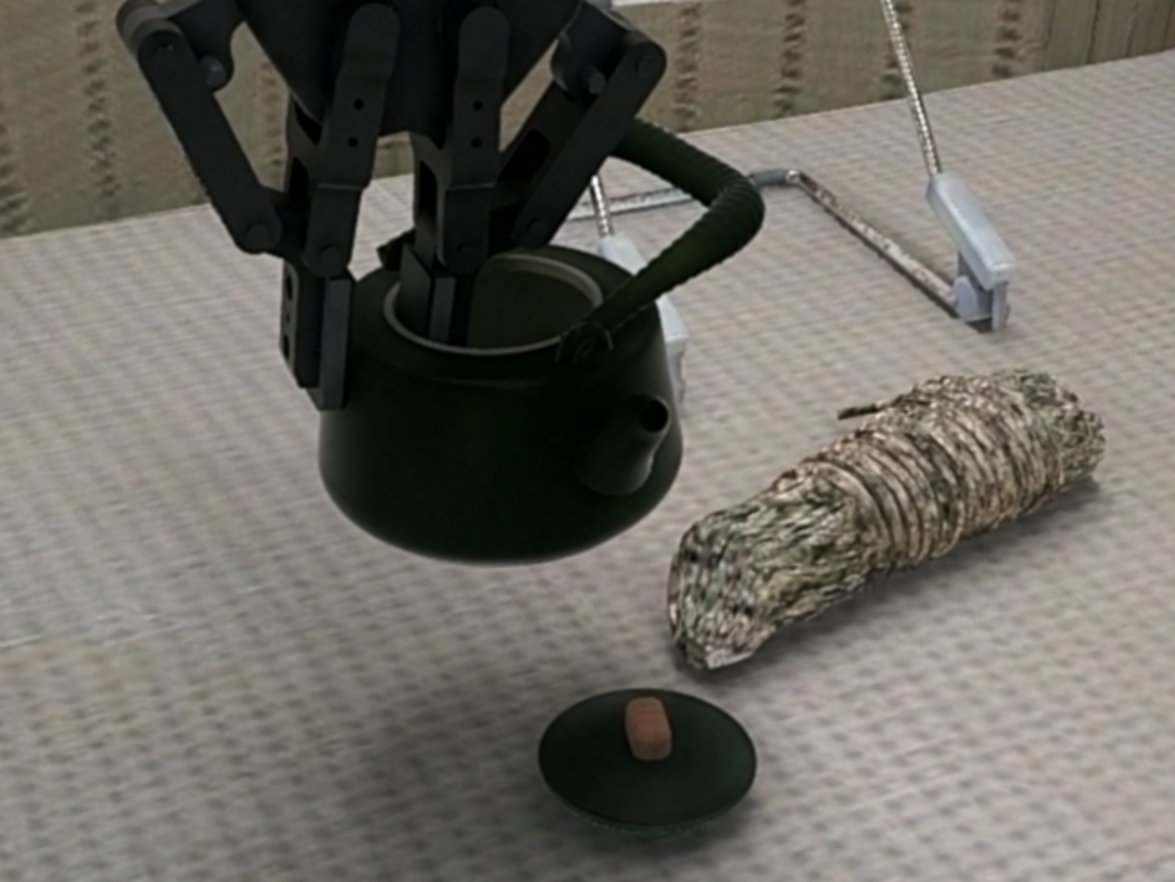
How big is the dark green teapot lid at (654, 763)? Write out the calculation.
Physical size: about 6.1 cm
Opposite edges: (537, 763), (757, 763)
Size in the image = 757 - 537 = 220 px
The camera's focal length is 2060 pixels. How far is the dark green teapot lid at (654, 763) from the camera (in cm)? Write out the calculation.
Distance from the camera = focal length * physical size / size in the image = 2060 * 6.1 / 220 = 57.1 cm
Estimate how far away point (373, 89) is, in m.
0.472
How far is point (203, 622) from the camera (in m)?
0.640
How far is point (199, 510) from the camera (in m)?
0.692
